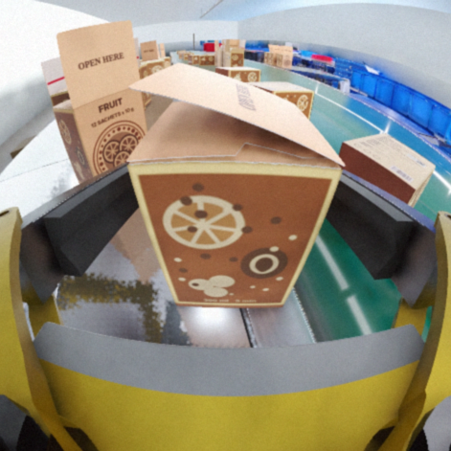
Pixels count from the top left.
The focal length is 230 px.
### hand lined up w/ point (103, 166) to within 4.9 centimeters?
no

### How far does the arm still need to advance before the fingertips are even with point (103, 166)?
6.7 centimeters

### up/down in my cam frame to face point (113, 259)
down

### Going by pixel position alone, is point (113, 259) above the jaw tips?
no

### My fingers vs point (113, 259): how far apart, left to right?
9.1 centimeters to the left

